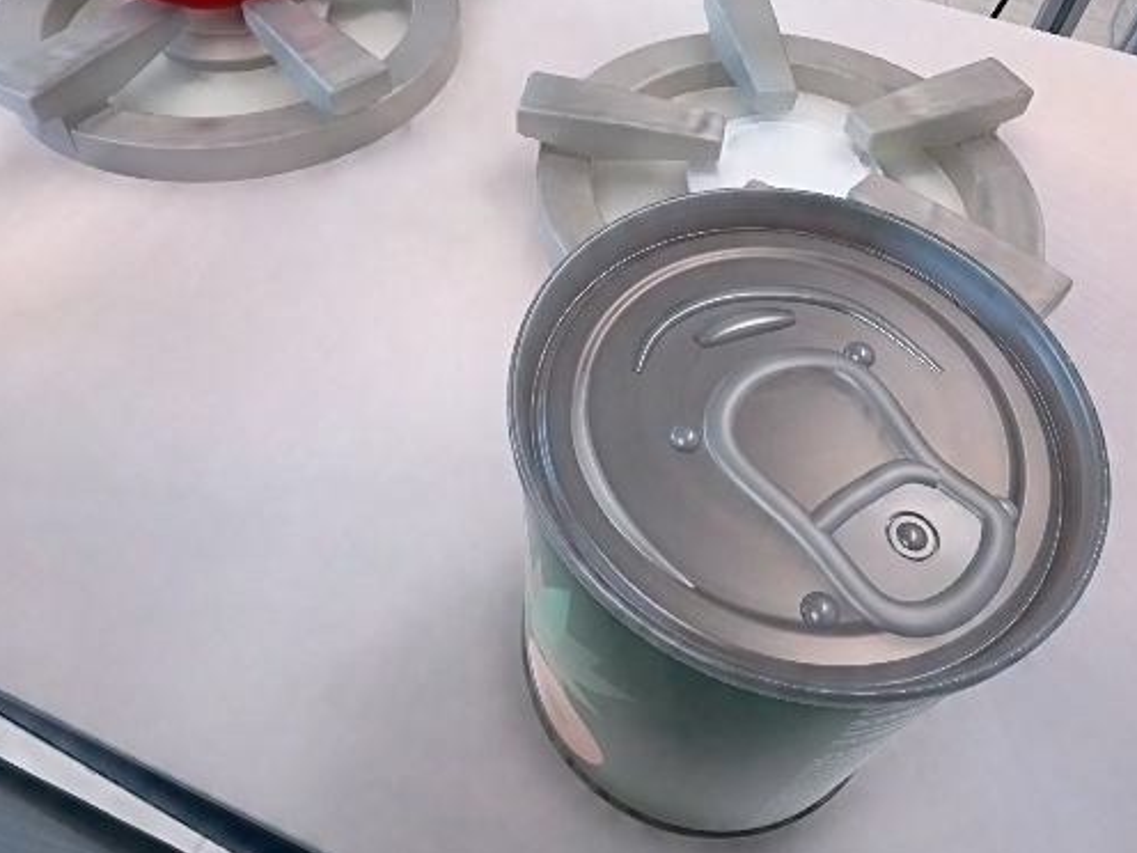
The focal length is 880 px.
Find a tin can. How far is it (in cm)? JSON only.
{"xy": [720, 663], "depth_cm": 8.1}
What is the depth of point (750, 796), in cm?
11.9
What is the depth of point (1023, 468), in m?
0.102
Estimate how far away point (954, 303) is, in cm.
11.7
